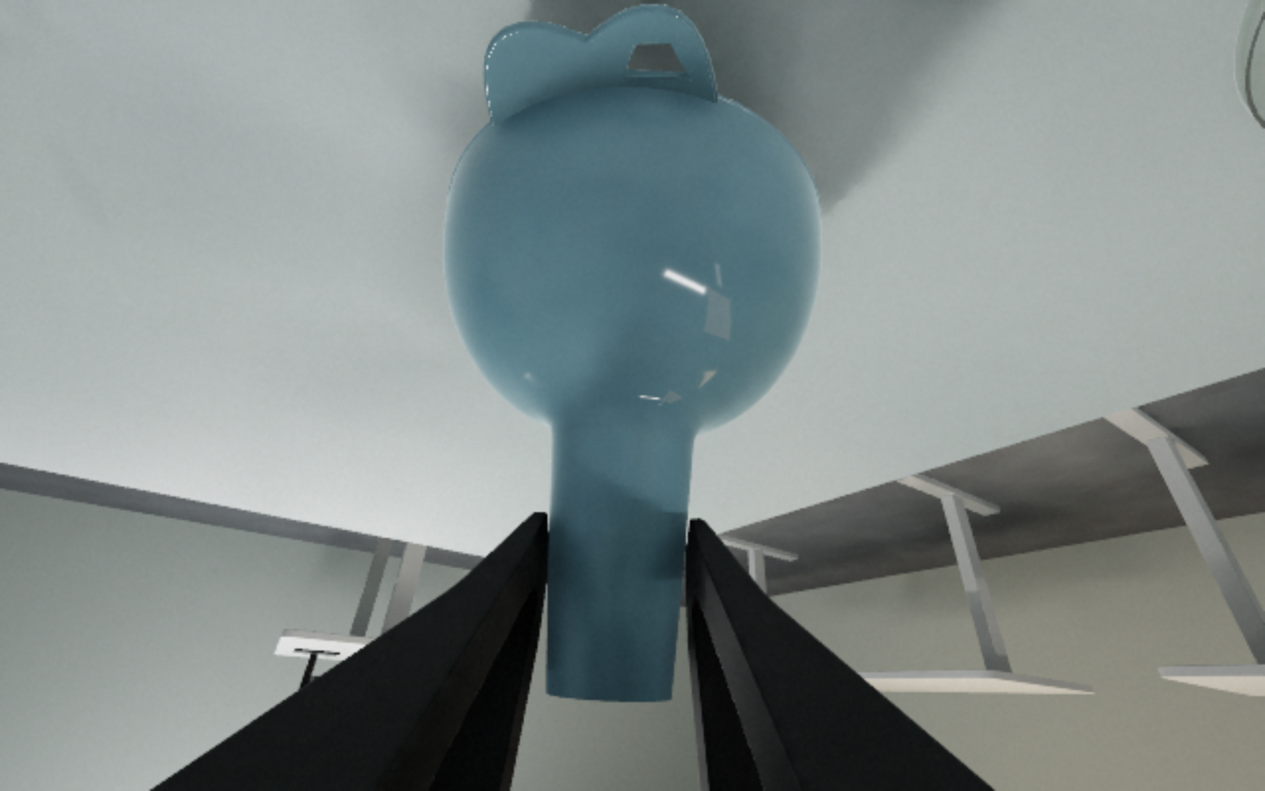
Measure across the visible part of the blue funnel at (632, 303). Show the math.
Actual span ~ 12.2 cm
Opposite edges: (632, 6), (632, 702)
Span in pixels = 702 - 6 = 696 px
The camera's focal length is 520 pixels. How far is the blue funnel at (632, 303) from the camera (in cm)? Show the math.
Distance from the camera = focal length * actual span / span in pixels = 520 * 12.2 / 696 = 9.1 cm
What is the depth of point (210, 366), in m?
0.27
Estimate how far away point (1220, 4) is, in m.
0.11
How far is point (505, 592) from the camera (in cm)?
7.7
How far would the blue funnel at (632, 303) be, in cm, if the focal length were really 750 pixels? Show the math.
Distance from the camera = focal length * actual span / span in pixels = 750 * 12.2 / 696 = 13.1 cm
